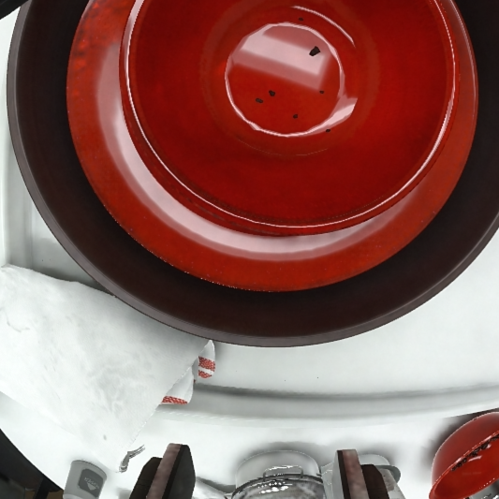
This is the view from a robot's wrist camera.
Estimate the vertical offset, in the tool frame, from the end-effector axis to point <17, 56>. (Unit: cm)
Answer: 16.7 cm up.
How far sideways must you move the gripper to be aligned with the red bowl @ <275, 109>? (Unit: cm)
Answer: 0.3 cm right.
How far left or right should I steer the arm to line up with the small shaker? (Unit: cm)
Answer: 21.4 cm left.
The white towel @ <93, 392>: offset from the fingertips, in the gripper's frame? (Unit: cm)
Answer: 11.2 cm left, 3.0 cm down, 6.5 cm forward.
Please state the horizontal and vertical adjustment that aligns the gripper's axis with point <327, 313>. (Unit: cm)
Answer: 3.4 cm right, 1.7 cm up.
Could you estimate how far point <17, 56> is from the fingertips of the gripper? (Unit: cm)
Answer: ~21.7 cm.
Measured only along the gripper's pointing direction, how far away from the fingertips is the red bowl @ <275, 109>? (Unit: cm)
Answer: ~11.1 cm.
